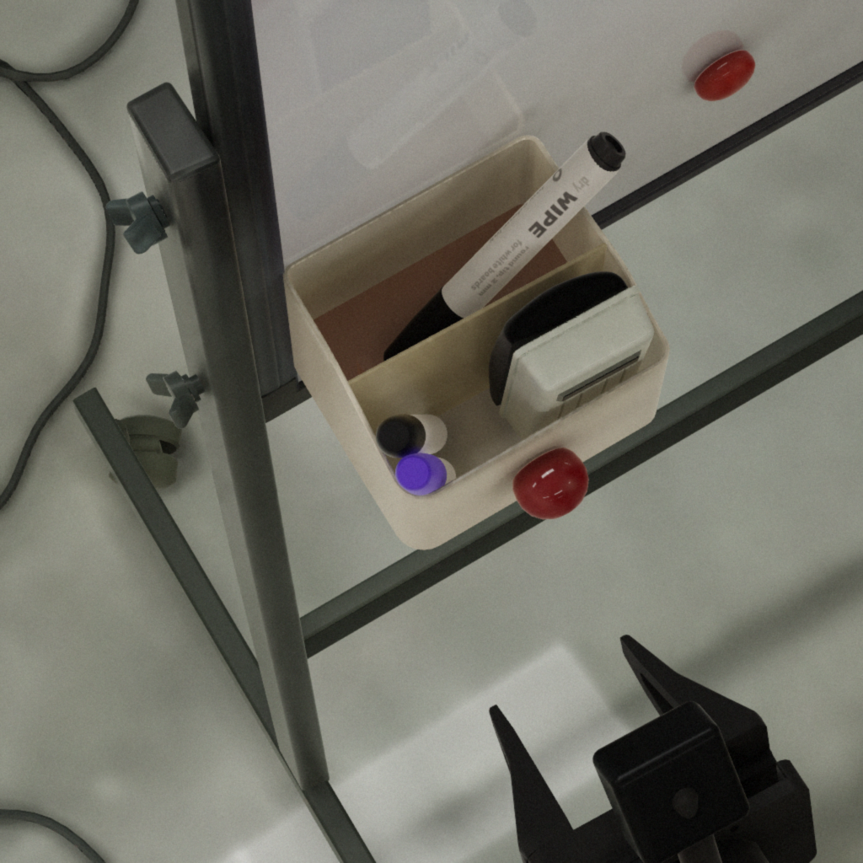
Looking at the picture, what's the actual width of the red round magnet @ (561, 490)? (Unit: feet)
0.1 feet
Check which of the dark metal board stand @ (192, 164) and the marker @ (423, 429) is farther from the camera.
the marker
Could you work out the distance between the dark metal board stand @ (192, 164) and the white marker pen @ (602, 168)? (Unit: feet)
0.7 feet
